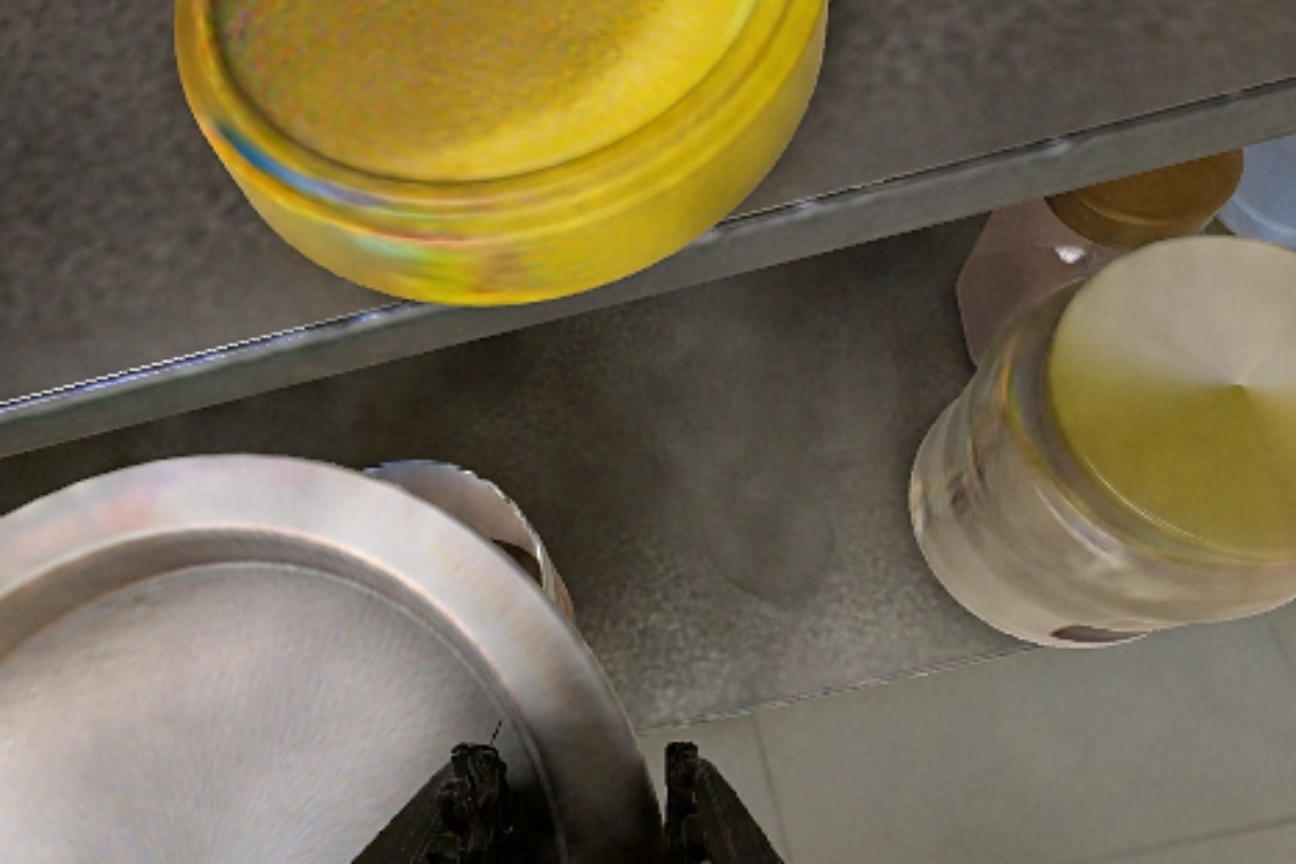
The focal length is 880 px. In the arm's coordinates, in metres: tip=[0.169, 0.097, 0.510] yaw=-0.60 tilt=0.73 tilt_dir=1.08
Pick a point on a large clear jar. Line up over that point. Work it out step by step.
Large clear jar: pixel (1111, 535)
Where the gripper would land: (681, 753)
Gap right in the picture ≈ 0.144 m
Gap up in the picture ≈ 0.073 m
Picture right, in the arm's axes = (cos(yaw), sin(yaw)) = (cos(-0.60), sin(-0.60)) = (0.825, -0.565)
Picture up, in the arm's axes = (-sin(yaw), cos(yaw)) = (0.565, 0.825)
Move = gap right × picture right + gap up × picture up = 0.144 × (0.825, -0.565) + 0.073 × (0.565, 0.825) = (0.160, -0.021) m
Target = tip + move = (0.169, 0.097) + (0.160, -0.021) = (0.329, 0.076) m
Distance to move = √(0.160² + (-0.021)²) = 0.161 m
Lined up before the move (within 0.02 m)? 0.161 ≥ 0.02, so no
